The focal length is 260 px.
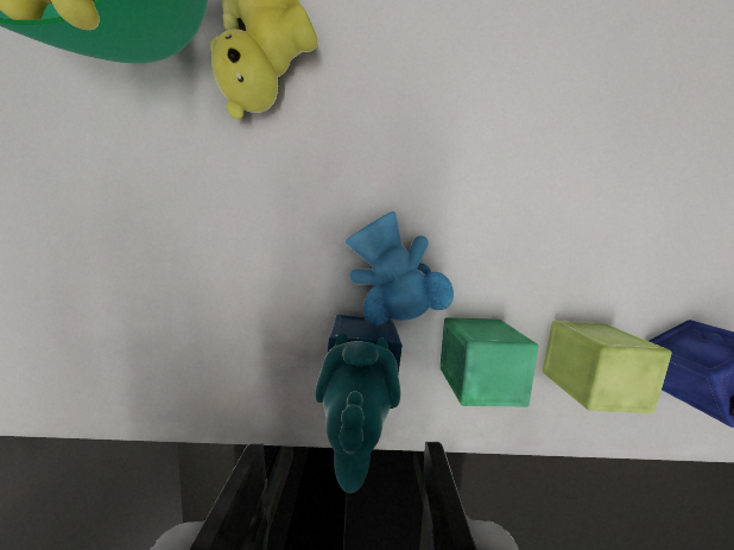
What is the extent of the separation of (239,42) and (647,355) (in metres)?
0.362

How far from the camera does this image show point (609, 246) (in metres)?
0.230

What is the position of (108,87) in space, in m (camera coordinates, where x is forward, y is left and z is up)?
(0.203, 0.203, 0.148)

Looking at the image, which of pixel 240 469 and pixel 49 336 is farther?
pixel 49 336

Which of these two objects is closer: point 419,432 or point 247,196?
point 247,196

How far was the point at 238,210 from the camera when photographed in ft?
0.725

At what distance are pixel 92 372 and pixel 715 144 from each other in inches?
23.50

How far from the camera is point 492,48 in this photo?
0.658 feet

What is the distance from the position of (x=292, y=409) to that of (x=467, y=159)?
0.931 ft

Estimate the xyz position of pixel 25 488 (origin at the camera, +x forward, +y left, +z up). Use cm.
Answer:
(51.9, 68.1, -42.7)

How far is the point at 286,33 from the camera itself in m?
0.171

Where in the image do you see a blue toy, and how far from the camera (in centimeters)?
(410, 294), 19.4 centimeters

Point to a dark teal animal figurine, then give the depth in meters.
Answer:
[352,393], 0.133 meters

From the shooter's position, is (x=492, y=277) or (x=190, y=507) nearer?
(x=492, y=277)

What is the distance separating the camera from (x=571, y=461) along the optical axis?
3.276 ft

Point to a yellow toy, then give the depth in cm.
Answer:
(274, 37), 17.1 cm

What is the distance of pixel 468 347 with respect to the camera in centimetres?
18.8

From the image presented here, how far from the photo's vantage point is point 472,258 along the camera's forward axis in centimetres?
23.1

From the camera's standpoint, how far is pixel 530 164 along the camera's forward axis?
21.7 centimetres

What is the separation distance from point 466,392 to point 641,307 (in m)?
0.201

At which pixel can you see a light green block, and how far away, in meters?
[586, 361], 0.203 meters
